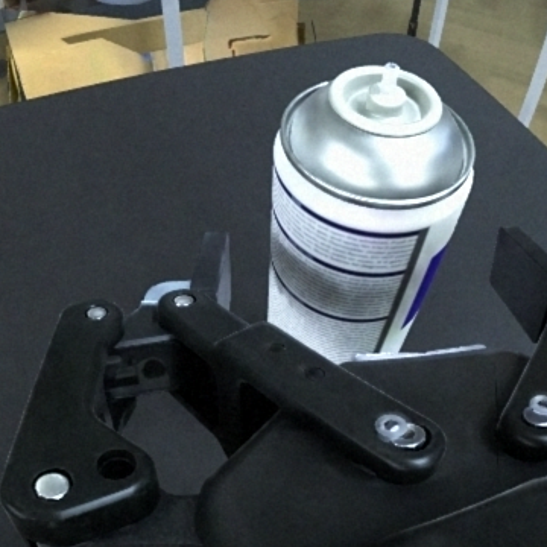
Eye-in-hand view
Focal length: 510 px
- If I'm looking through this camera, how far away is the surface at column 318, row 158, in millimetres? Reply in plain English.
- In this image, the depth of the surface at column 318, row 158 is roughly 128 mm.
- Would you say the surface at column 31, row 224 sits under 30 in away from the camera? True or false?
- true
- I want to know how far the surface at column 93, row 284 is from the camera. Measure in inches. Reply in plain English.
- The z-distance from the camera to the surface at column 93, row 284 is 12.0 in.
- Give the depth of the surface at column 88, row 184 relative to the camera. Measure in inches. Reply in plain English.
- The surface at column 88, row 184 appears at a camera distance of 14.0 in.
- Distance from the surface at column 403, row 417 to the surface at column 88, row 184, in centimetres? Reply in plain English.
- The surface at column 88, row 184 and the surface at column 403, row 417 sit about 33.0 cm from each other.
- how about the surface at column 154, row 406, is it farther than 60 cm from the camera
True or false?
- false
